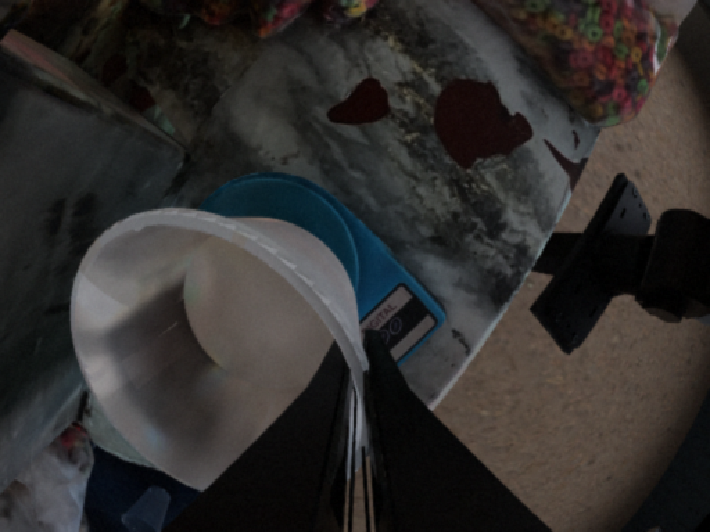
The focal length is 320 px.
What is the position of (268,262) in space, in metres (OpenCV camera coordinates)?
(-0.019, -0.001, 0.067)

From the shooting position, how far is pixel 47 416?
0.568ft

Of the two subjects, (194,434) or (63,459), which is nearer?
(194,434)

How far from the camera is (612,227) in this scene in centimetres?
26.3

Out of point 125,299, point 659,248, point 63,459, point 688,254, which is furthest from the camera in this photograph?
point 63,459

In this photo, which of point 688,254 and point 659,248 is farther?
point 659,248

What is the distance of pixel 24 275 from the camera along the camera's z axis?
103mm

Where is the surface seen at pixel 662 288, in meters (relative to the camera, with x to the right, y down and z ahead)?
(0.233, 0.017, 0.161)

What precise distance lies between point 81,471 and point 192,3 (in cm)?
59.3

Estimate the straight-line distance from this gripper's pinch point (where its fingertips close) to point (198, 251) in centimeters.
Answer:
9.0

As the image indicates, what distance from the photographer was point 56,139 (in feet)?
0.28

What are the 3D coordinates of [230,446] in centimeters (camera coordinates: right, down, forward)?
(-5.4, 7.9, 11.5)

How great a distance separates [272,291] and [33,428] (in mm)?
283

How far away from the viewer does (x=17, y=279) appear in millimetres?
98

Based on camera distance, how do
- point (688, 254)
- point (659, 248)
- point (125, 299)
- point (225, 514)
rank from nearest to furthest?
point (225, 514) → point (125, 299) → point (688, 254) → point (659, 248)

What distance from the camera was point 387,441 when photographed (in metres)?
0.05

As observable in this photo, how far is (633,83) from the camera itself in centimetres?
18.5

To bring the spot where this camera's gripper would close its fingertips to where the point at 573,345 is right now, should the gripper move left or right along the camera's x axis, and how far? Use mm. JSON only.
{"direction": "right", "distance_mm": 229}

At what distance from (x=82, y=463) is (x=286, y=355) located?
0.45 meters

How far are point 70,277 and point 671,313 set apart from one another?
426mm

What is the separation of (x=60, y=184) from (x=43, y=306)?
8.8 centimetres

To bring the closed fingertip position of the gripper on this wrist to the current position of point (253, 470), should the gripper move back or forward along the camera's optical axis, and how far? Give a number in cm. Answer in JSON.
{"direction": "back", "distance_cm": 5.9}

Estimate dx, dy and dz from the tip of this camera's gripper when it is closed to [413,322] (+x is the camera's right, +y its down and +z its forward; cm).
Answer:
(4.7, 2.0, 15.1)

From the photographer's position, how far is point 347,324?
0.231 feet

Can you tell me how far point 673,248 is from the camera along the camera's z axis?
15.3cm

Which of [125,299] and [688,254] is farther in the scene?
[688,254]

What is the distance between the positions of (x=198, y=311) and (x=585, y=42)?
0.36 metres
